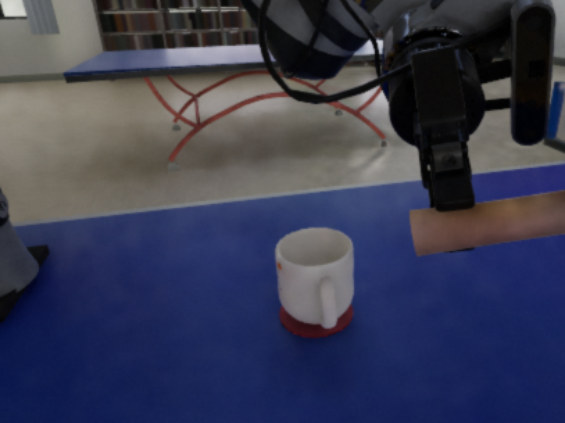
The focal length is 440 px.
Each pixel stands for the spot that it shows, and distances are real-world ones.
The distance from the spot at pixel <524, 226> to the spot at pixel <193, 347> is 39.1 cm.
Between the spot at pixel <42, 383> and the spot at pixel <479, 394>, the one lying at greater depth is the spot at pixel <42, 383>.
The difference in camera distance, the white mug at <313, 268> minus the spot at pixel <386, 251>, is -19.2 cm.
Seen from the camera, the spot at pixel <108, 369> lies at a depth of 48.9 cm.
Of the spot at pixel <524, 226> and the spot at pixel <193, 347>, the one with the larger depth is the spot at pixel <193, 347>.
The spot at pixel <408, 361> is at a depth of 45.3 cm.
